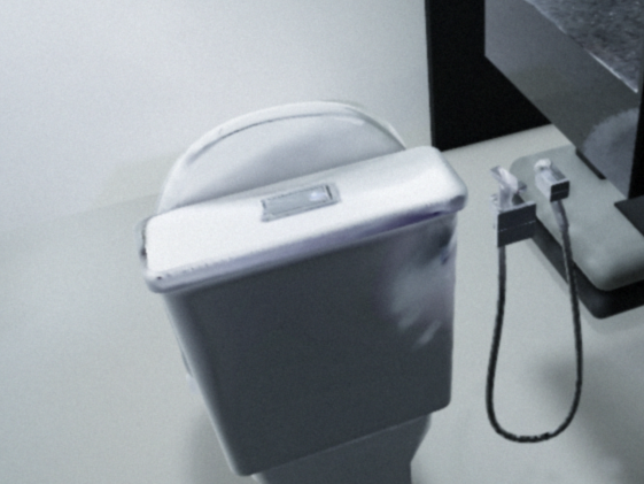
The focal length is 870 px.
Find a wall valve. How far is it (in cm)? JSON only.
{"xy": [511, 223], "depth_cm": 106.1}
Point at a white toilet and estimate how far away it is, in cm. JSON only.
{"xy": [320, 370], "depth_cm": 110.3}
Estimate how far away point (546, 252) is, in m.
2.049
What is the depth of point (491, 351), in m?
1.263
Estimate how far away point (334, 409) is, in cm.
115.9
